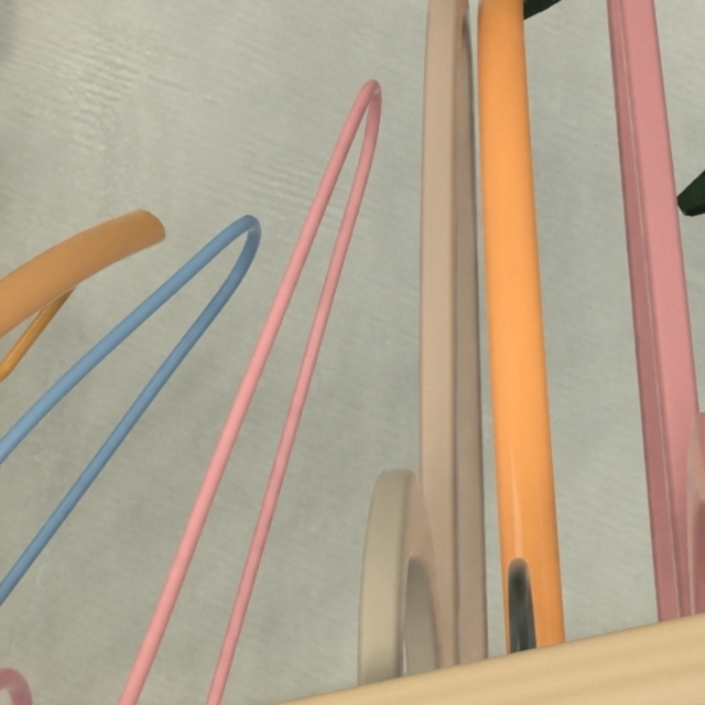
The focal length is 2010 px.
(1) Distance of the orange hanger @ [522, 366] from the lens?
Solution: 414 mm
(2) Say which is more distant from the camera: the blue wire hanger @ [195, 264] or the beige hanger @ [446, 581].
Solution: the blue wire hanger
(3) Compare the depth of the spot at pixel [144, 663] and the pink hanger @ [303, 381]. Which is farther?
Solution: the pink hanger @ [303, 381]
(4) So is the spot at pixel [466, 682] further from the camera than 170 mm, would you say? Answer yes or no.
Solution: yes
